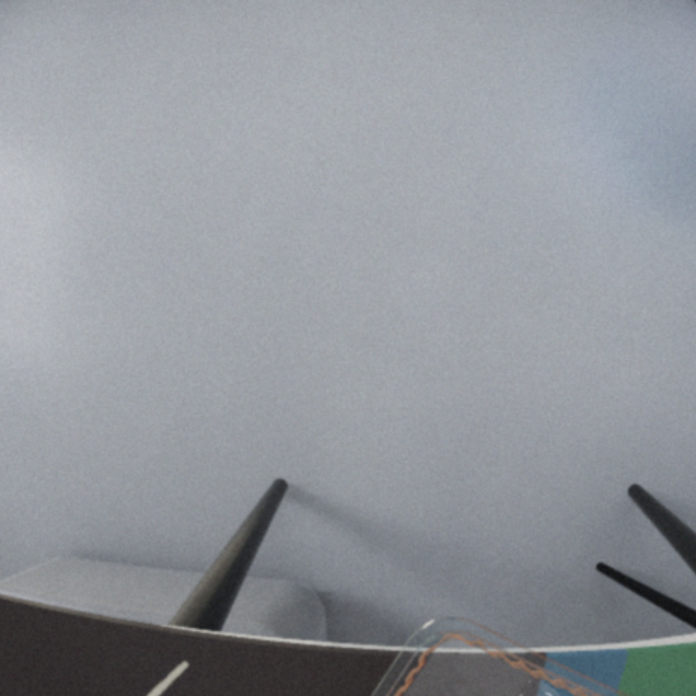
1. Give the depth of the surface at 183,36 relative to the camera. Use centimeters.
99.5
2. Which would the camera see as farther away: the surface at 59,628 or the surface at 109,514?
surface at 109,514
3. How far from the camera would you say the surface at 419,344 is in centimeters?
87.5
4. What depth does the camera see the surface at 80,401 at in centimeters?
94.4
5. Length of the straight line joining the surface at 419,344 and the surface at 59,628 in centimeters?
74.9
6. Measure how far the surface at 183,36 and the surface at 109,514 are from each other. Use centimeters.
90.2
